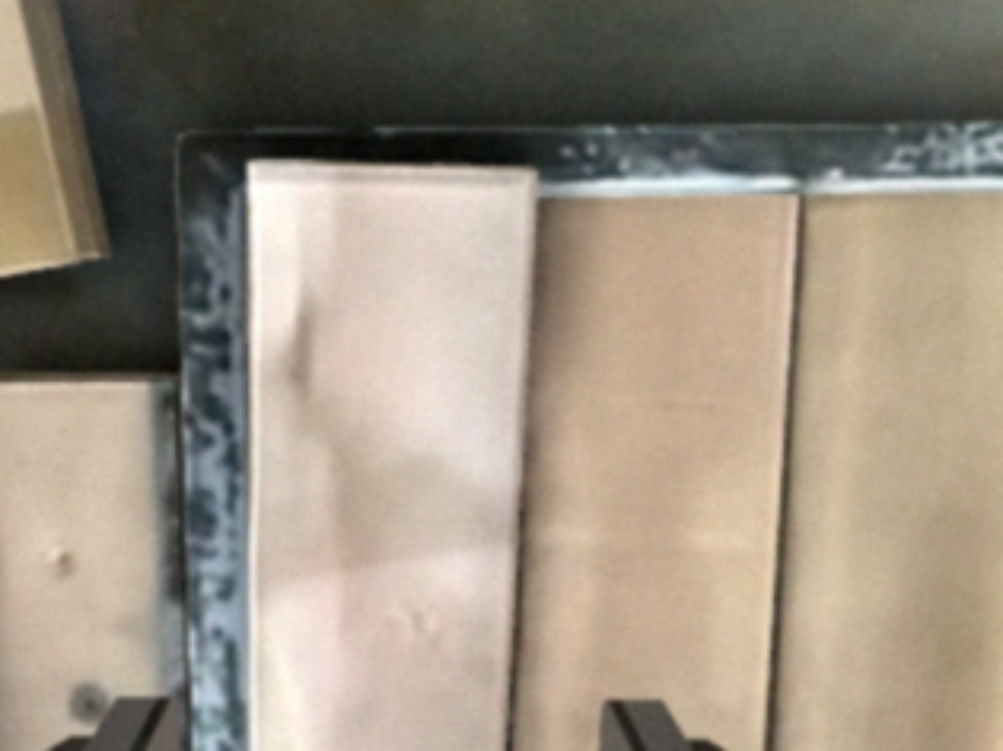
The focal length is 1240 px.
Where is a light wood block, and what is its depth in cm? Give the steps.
Location: (377, 383)
Opposite edges: (249, 560), (515, 560)
Span in pixels = 515 − 249 = 266 px
Physical span ≈ 4.6 cm
Depth = focal length × physical span ÷ span in pixels = 1240 × 4.6 ÷ 266 = 21.4 cm
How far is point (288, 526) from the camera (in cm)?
21.3
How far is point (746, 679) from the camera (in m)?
0.226
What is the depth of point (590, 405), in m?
0.217
